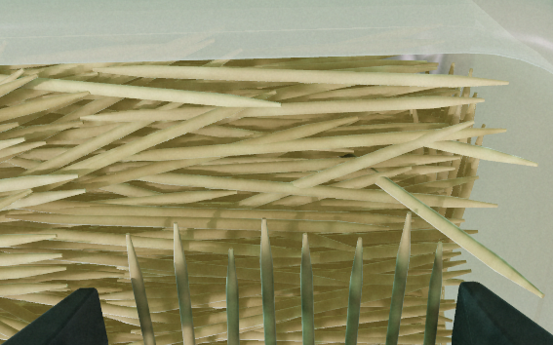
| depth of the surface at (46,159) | 11.2 cm |
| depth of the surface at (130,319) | 12.8 cm |
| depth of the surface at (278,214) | 11.0 cm |
